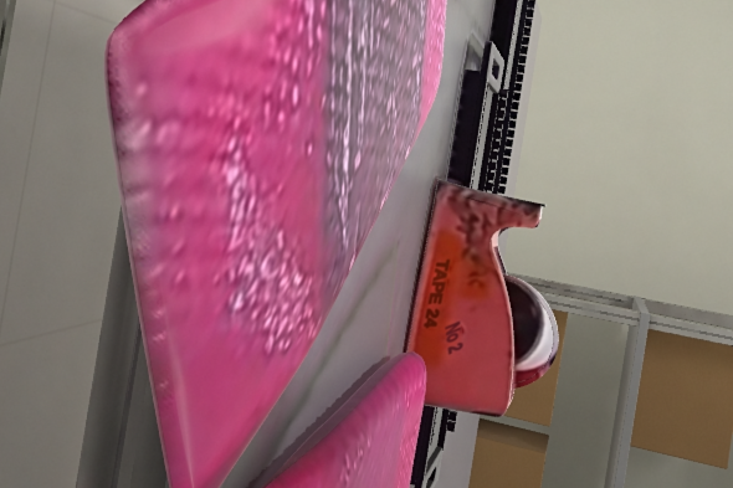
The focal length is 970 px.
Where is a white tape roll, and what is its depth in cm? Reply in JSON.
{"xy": [538, 338], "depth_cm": 82.9}
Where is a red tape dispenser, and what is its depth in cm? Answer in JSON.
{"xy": [462, 311], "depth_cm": 82.9}
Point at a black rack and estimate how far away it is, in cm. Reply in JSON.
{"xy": [466, 142], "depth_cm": 92.6}
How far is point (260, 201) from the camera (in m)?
0.321
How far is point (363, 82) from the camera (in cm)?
39.6
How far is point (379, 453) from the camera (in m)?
0.584
